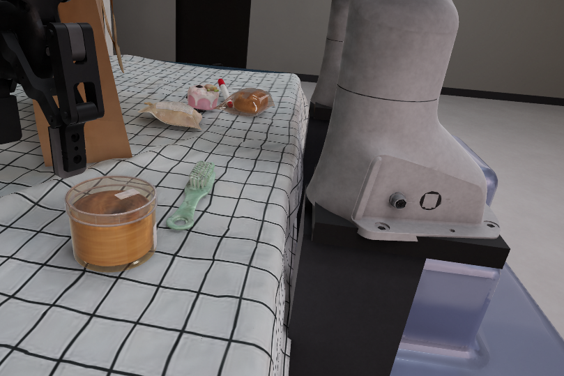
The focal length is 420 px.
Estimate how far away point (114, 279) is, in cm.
38.8
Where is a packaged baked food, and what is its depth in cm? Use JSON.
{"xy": [248, 100], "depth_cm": 86.6}
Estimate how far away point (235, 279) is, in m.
0.394
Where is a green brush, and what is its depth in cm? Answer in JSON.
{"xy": [199, 172], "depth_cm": 56.4}
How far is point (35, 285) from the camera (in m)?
0.373
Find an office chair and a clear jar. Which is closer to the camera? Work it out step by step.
Office chair: pixel (206, 2), depth ~ 184.8 cm
Clear jar: pixel (126, 255), depth ~ 38.9 cm
Compare the depths: 38.9 < 184.8
Answer: clear jar
